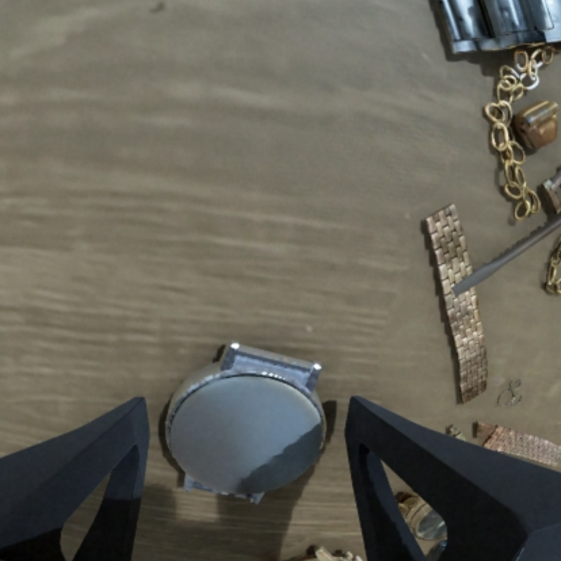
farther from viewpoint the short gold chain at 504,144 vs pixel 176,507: pixel 176,507
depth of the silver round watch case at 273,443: 0.114 meters
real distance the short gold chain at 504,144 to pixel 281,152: 0.063 meters
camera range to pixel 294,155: 0.101 meters
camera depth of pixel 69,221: 0.099 meters
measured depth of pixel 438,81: 0.098 meters
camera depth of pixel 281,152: 0.100 meters
